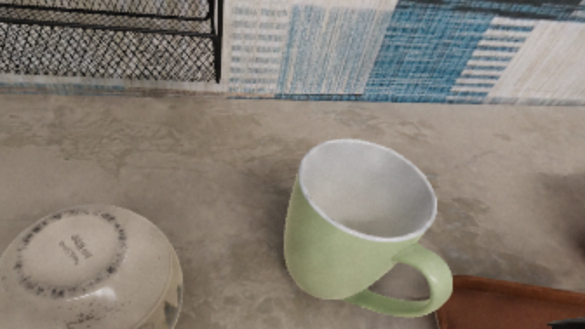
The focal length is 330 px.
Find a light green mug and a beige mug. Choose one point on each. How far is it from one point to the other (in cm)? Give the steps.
Light green mug: at (336, 242), depth: about 18.6 cm
Beige mug: at (58, 307), depth: about 15.1 cm
Gap in the image plane: about 13.7 cm
Depth gap = 18.6 - 15.1 = 3.5 cm
Distance = sqrt(gap in the image plane^2 + depth gap^2) = sqrt(13.7^2 + 3.5^2) = 14.1 cm
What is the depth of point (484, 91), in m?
0.52
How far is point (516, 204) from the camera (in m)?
0.36
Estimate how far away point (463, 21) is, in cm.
43.3
